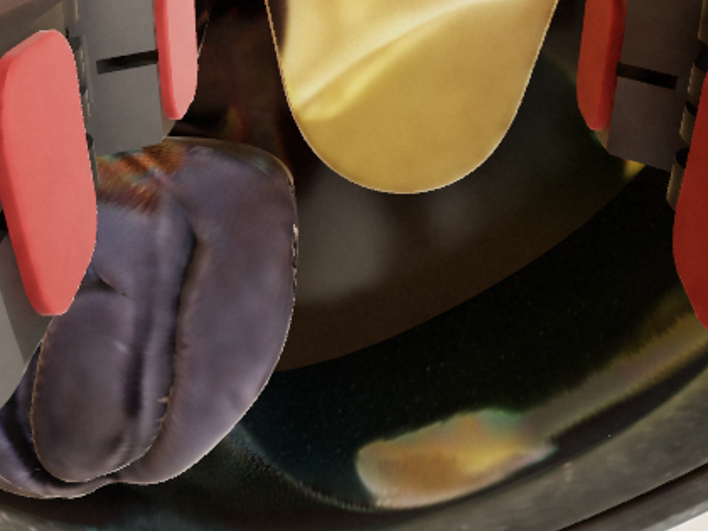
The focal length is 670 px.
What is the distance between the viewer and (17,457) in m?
0.20

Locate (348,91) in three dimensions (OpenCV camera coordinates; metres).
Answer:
(-0.002, -0.048, 0.181)

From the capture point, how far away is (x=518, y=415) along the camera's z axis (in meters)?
0.21

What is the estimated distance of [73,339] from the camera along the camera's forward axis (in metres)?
0.20

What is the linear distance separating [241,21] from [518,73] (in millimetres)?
91

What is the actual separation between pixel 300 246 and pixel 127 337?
8.0 cm

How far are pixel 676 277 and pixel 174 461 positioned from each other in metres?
0.17

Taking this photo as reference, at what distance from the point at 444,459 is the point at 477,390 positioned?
1.04 inches

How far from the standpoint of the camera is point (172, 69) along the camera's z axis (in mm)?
132

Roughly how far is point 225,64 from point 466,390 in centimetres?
13.7

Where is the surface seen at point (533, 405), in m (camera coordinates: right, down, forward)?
(0.057, 0.045, 0.205)

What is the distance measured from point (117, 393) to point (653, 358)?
0.16m

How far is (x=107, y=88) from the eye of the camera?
0.409ft

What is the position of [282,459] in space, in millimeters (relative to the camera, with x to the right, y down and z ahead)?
(-27, 73, 245)

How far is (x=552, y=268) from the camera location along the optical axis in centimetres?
23.7

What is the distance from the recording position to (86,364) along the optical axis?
0.20 meters

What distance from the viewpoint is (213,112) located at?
0.22 metres

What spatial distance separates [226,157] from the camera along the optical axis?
20.3cm
